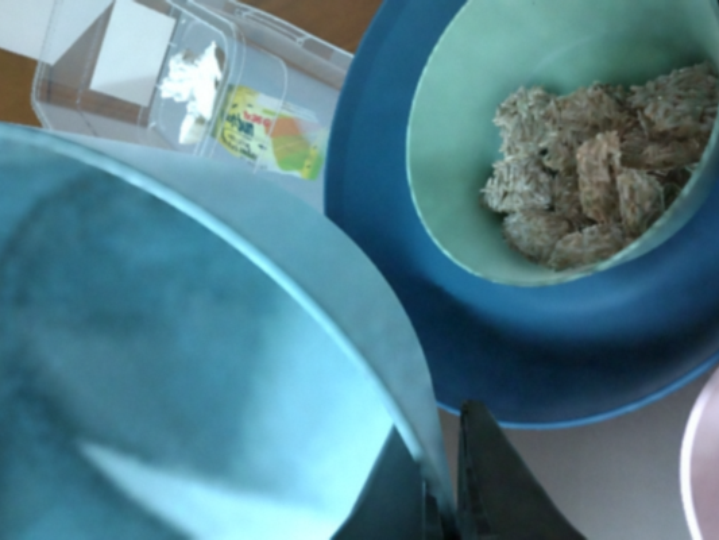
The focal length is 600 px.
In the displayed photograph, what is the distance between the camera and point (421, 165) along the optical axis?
24.8 cm

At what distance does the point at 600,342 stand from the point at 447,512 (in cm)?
18.0

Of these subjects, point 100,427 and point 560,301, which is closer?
point 100,427

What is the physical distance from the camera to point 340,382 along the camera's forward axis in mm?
117

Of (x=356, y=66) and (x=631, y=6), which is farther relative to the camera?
(x=356, y=66)

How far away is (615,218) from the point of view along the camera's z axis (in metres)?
0.202

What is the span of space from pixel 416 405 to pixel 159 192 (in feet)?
0.120

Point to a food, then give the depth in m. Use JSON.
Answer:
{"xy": [518, 182], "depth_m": 0.244}

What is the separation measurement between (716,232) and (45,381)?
207 mm

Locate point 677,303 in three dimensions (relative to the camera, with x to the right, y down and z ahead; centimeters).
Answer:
(11.1, 1.2, 20.7)

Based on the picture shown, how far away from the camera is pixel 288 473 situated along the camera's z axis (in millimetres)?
128

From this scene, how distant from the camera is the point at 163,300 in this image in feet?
0.399

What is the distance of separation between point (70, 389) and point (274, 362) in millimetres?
51

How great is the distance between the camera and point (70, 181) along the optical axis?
11.2 centimetres

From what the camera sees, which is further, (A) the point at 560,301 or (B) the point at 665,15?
(A) the point at 560,301

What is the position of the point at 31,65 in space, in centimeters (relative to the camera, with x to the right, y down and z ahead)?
(-45.0, -28.1, 83.4)

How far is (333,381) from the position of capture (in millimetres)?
117

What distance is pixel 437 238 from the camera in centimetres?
23.1
